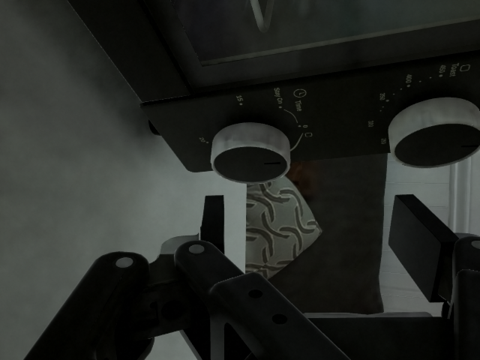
1. What direction, left or right, puts the gripper in line with the spot at x=459, y=119?
right
2. Calculate the tool-frame translation, excluding approach, that aligns the gripper with the spot at x=40, y=191. [m]
left 0.106; up 0.004
3. Quick check: fingertips to the spot at x=40, y=191, along the approach axis, how far (m)? Digits only.
0.015
4. Give me the in-plane correction for aiming the gripper at the spot at x=45, y=232. [m]
left 0.106; down 0.013
